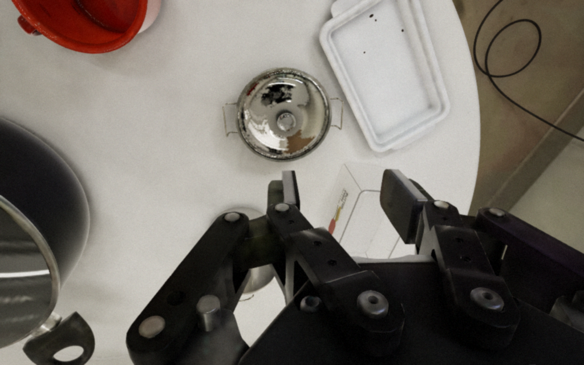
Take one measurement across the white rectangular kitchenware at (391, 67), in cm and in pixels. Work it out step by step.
True size ≈ 10.4 cm
Edge pixels: (339, 83), (435, 54)
Apparent size = √((435 − 339)² + (83 − 54)²) = 100 px
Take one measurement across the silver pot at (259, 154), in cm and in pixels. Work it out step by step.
True size ≈ 10.0 cm
Edge pixels: (250, 80), (313, 151)
Apparent size = √((313 − 250)² + (151 − 80)²) = 95 px
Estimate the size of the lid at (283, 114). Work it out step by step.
True size ≈ 9.3 cm
Edge pixels: (238, 114), (328, 114)
Apparent size = 328 − 238 = 90 px
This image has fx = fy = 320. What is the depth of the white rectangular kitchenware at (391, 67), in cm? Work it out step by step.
Depth = focal length × true size ÷ apparent size = 320 × 10.4 ÷ 100 = 33.3 cm
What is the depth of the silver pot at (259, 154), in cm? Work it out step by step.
Depth = focal length × true size ÷ apparent size = 320 × 10.0 ÷ 95 = 33.7 cm
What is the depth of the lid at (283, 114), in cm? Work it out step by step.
Depth = focal length × true size ÷ apparent size = 320 × 9.3 ÷ 90 = 33.1 cm
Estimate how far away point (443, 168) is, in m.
0.433
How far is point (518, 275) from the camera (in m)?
0.108
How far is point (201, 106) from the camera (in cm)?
35.0
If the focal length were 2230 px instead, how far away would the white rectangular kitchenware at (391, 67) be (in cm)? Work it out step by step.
Depth = focal length × true size ÷ apparent size = 2230 × 10.4 ÷ 100 = 231.9 cm
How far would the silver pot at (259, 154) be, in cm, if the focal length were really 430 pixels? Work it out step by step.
Depth = focal length × true size ÷ apparent size = 430 × 10.0 ÷ 95 = 45.3 cm
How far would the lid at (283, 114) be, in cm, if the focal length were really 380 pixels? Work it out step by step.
Depth = focal length × true size ÷ apparent size = 380 × 9.3 ÷ 90 = 39.3 cm
